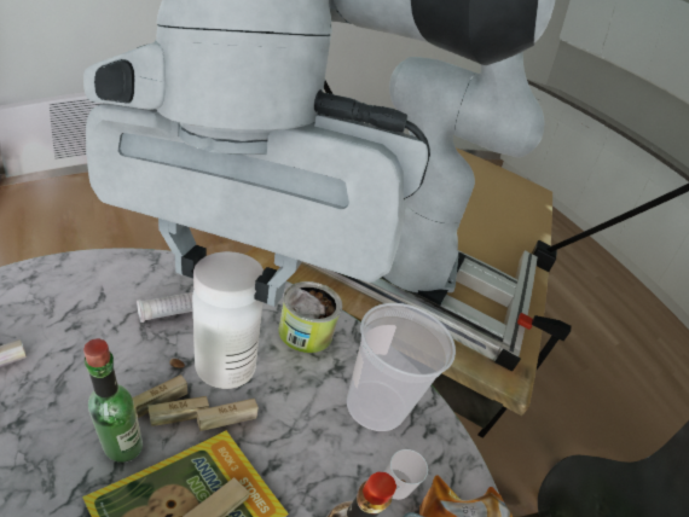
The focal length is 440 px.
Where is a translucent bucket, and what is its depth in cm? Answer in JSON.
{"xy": [382, 365], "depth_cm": 47.0}
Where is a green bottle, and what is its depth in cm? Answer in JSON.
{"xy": [120, 429], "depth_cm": 42.7}
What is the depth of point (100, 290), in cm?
68.5
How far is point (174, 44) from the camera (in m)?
0.168
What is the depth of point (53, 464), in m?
0.456
